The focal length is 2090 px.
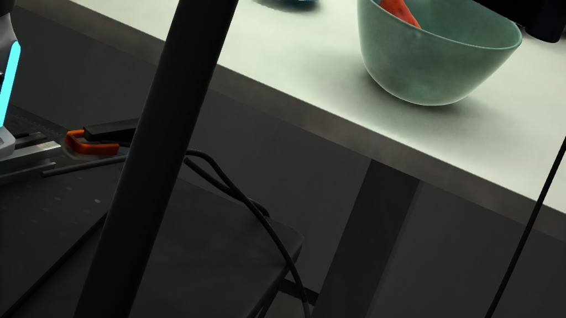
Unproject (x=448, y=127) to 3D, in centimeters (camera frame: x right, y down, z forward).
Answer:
(15.6, -3.0, 196.2)

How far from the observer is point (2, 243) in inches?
61.07

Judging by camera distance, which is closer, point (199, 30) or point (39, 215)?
point (199, 30)

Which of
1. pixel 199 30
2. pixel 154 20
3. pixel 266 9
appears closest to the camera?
pixel 199 30

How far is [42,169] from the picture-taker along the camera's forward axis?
65.84 inches

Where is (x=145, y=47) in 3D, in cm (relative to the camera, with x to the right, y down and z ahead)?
(-12.7, -10.3, 192.9)

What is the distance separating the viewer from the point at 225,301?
161.4cm

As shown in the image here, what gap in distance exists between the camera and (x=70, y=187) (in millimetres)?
1672

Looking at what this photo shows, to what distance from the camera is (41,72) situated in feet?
10.717

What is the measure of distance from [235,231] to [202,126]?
4.912 ft

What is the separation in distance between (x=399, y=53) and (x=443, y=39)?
1.86 inches

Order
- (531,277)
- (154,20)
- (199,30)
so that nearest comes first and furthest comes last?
(199,30) → (154,20) → (531,277)

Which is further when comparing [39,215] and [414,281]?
[414,281]

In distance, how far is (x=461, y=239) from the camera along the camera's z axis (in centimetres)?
315.9

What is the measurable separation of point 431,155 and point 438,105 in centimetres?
11.0

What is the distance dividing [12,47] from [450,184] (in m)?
0.486

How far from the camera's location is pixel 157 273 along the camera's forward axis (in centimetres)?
161.9

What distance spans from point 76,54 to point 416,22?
52.68 inches

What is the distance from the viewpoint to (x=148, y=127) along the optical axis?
131.6cm

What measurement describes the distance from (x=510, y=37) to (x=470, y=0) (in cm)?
6.9

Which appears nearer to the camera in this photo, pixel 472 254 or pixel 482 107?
pixel 482 107

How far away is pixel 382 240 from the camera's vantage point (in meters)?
2.385

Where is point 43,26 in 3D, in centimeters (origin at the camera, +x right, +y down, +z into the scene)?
(-37.2, -20.7, 324.2)
